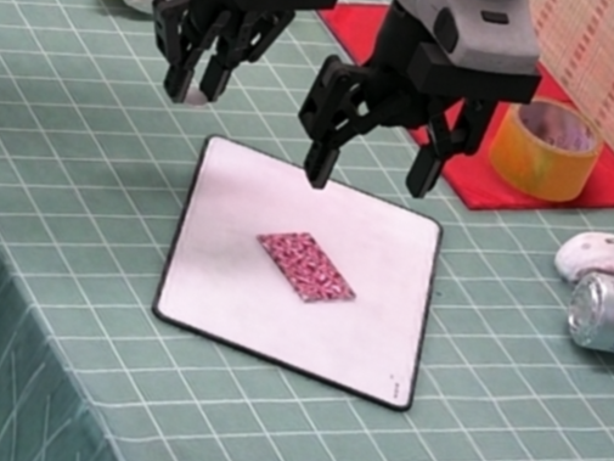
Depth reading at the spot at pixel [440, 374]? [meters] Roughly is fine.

2.7 meters

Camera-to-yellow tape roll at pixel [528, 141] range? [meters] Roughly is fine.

3.0 meters

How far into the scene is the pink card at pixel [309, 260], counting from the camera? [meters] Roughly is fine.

2.8 meters

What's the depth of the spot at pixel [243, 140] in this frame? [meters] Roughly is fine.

2.9 meters

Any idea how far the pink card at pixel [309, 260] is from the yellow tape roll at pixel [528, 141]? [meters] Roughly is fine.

0.3 meters

